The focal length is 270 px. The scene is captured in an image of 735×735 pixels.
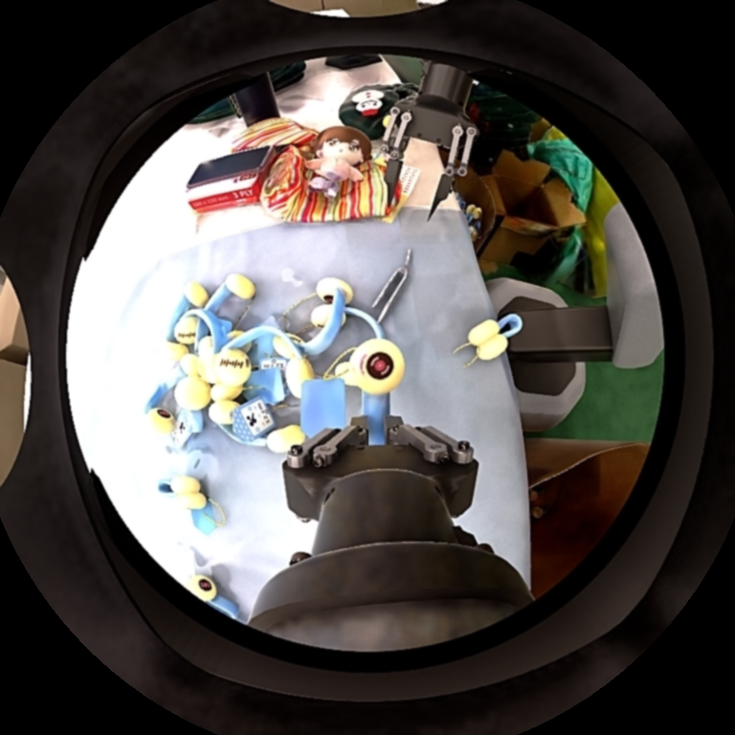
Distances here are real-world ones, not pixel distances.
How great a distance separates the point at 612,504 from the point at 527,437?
464mm

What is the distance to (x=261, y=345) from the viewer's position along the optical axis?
342 mm

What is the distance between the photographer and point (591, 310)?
1.775ft

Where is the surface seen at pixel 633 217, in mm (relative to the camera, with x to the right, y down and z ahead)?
(14, -8, 8)

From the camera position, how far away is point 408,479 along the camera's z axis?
0.09 meters

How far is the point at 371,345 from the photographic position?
205mm

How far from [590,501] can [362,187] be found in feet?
3.98

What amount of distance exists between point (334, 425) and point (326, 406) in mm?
18

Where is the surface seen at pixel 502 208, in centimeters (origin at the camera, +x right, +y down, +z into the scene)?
(50.5, -59.5, 81.4)

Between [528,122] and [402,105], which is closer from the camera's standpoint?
[402,105]

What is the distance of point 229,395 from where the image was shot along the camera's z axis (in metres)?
0.30

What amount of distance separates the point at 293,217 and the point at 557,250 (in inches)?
45.82

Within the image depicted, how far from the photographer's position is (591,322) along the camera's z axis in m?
0.54

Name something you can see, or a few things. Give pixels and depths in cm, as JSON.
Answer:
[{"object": "yellow blue accessory", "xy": [387, 364], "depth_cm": 20.3}, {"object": "open cardboard box", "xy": [516, 200], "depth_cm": 95.3}, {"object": "doll", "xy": [343, 159], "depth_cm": 35.6}]

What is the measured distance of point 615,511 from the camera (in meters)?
0.56

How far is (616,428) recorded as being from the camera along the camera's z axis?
965mm

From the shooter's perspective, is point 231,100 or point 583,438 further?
point 583,438

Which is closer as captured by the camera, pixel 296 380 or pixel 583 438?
pixel 296 380
